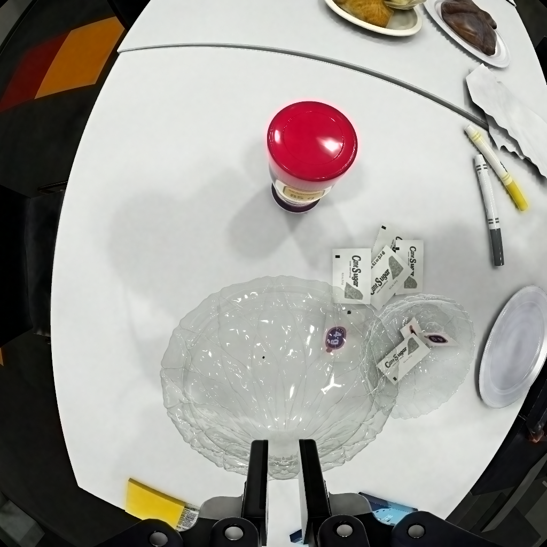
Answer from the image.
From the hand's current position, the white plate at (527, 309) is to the right.
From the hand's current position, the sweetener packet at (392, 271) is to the right.
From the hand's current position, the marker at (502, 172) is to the right.
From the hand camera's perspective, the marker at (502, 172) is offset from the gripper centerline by 19 cm up.
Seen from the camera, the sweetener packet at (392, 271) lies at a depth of 24 cm.
